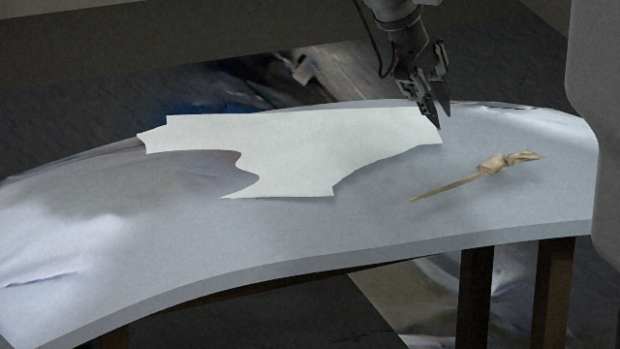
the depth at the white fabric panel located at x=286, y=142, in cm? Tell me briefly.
Roughly 266 centimetres from the viewpoint.

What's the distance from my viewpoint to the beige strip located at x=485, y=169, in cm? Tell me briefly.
Close to 259 centimetres.

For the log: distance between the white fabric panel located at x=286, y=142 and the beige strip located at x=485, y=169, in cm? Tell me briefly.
~29 centimetres

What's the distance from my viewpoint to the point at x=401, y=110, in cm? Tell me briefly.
276 centimetres.

